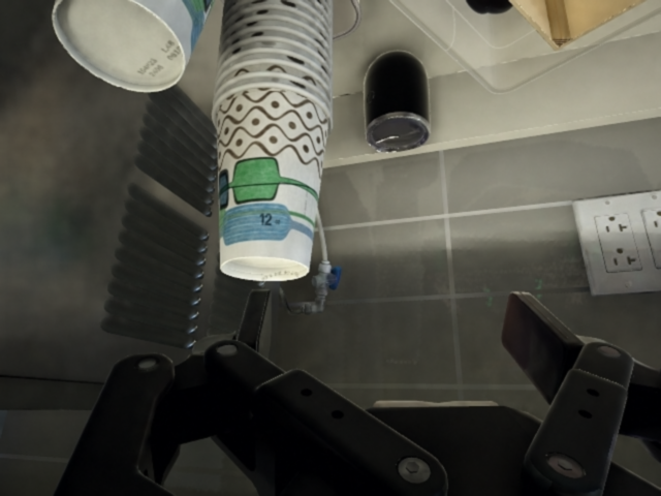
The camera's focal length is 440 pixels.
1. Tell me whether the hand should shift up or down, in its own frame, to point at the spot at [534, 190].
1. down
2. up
1. down
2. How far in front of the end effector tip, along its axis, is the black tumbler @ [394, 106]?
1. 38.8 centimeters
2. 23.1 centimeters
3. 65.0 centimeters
1. 38.8 centimeters
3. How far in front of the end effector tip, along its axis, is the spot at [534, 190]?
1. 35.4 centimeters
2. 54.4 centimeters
1. 35.4 centimeters
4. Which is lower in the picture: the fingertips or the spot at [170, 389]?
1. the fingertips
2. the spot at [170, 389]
2. the spot at [170, 389]
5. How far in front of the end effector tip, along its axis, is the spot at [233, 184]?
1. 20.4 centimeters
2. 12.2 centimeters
2. 12.2 centimeters
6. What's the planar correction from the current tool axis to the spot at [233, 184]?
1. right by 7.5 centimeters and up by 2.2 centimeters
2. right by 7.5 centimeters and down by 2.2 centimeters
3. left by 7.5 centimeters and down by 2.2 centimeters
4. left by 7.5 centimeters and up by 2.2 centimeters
4. left by 7.5 centimeters and up by 2.2 centimeters
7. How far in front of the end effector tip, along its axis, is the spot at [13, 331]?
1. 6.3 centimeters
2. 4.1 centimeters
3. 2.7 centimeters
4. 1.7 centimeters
2. 4.1 centimeters
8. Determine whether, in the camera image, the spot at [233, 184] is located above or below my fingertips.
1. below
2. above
2. above
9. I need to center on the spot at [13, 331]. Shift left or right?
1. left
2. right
1. left
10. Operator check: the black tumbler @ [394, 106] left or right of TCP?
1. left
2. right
2. right
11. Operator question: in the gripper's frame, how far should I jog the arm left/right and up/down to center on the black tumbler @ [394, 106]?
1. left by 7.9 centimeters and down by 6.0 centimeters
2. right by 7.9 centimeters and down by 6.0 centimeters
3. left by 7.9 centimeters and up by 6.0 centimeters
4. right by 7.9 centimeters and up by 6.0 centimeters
4. right by 7.9 centimeters and up by 6.0 centimeters
